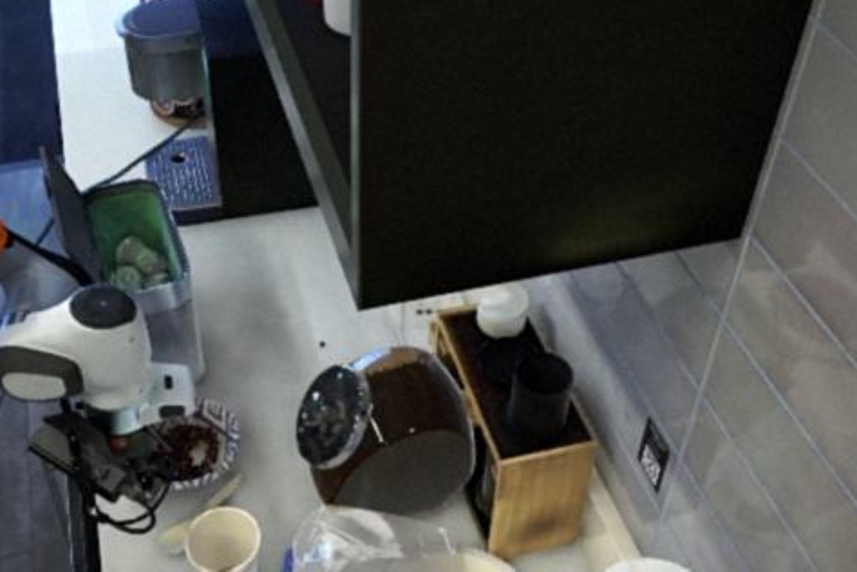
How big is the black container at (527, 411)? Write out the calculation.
Physical span ≈ 11.0 cm
Edges: (535, 445), (539, 351)
Span in the image = √((539 - 535)² + (445 - 351)²) = 94 px
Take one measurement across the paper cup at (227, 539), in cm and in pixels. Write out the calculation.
Physical span ≈ 8.8 cm
Edges: (184, 539), (260, 539)
Span in the image = 260 - 184 = 76 px
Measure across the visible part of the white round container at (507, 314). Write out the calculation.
Physical span ≈ 6.4 cm
Edges: (477, 310), (527, 310)
Span in the image = 527 - 477 = 50 px
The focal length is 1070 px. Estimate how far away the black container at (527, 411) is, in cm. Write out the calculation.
Distance from the camera = focal length · physical span / span in the image = 1070 · 11.0 / 94 = 125.2 cm
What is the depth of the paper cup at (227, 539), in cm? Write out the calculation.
Distance from the camera = focal length · physical span / span in the image = 1070 · 8.8 / 76 = 123.9 cm
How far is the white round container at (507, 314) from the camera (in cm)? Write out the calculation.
Distance from the camera = focal length · physical span / span in the image = 1070 · 6.4 / 50 = 137.0 cm
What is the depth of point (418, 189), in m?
0.789
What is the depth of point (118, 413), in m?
1.236
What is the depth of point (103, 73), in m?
2.197
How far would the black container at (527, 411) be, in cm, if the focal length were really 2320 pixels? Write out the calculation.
Distance from the camera = focal length · physical span / span in the image = 2320 · 11.0 / 94 = 271.5 cm
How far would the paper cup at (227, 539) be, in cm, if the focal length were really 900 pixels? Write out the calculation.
Distance from the camera = focal length · physical span / span in the image = 900 · 8.8 / 76 = 104.2 cm
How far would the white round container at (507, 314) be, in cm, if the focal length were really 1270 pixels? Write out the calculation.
Distance from the camera = focal length · physical span / span in the image = 1270 · 6.4 / 50 = 162.6 cm
